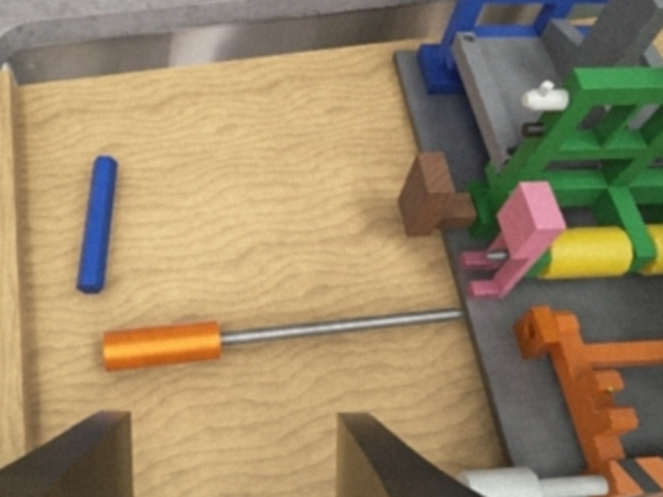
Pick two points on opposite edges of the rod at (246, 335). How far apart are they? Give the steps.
Actual size ~ 16.1 cm
Edge pixels: (103, 351), (464, 311)
Size in the image = sqrt((464 - 103)**2 + (351 - 311)**2) = 363 px
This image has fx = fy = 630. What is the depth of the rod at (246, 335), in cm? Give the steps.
Distance = focal length * actual size / size in the image = 630 * 16.1 / 363 = 27.9 cm
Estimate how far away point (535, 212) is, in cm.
24.2
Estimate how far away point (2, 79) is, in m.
0.34
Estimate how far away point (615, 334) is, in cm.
28.5
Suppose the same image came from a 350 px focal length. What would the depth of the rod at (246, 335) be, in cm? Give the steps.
Distance = focal length * actual size / size in the image = 350 * 16.1 / 363 = 15.5 cm
